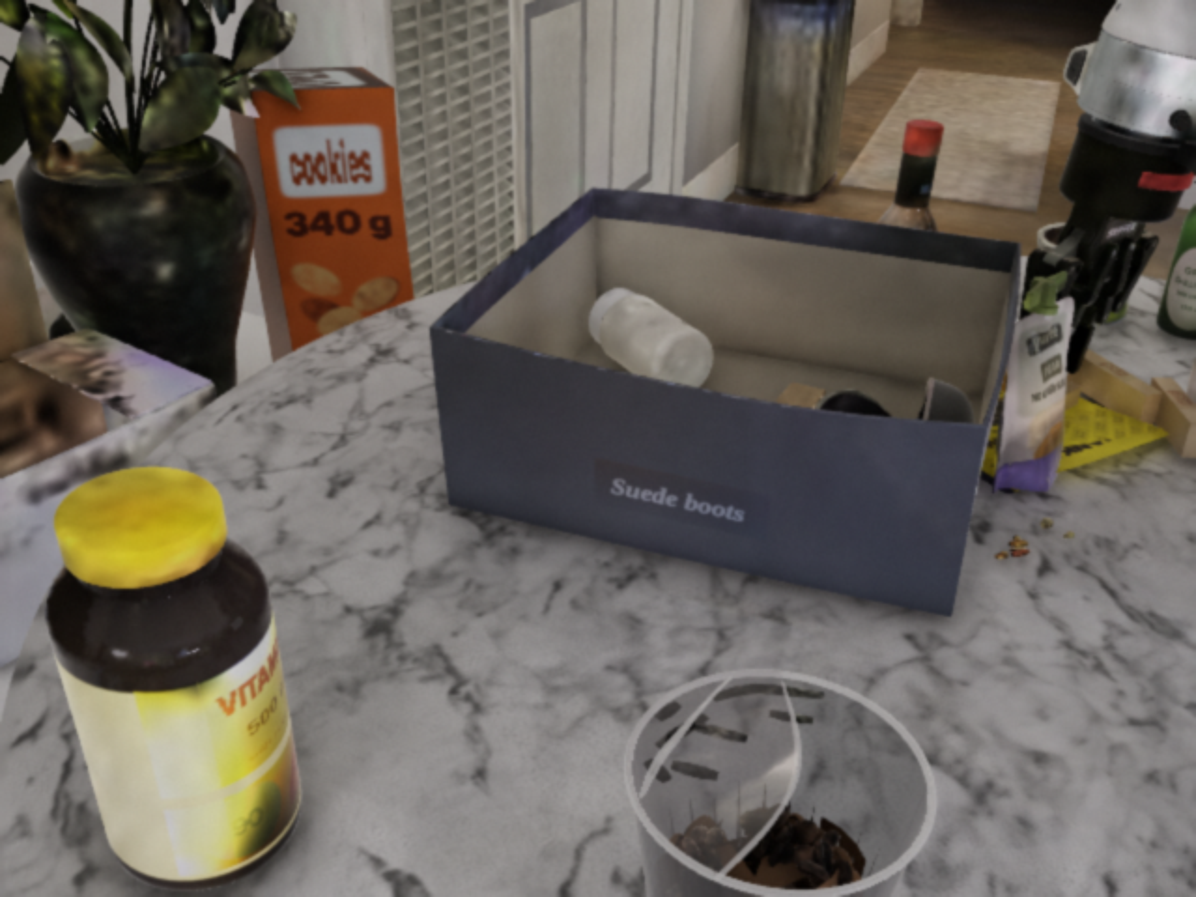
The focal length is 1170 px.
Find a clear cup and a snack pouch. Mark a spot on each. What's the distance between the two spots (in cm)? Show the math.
Clear cup: at (815, 737), depth: about 41.0 cm
Snack pouch: at (1045, 391), depth: about 71.5 cm
Difference in the image plane: about 23.9 cm
Depth difference = 71.5 - 41.0 = 30.5 cm
Straight-line distance = sqrt(difference in the image plane^2 + depth difference^2) = sqrt(23.9^2 + 30.5^2) = 38.7 cm
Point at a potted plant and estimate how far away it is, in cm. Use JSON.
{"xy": [133, 258], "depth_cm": 87.7}
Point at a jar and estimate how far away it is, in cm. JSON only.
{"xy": [170, 703], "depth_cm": 41.1}
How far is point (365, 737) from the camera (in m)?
0.54
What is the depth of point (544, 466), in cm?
66.8
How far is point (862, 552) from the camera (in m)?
0.62
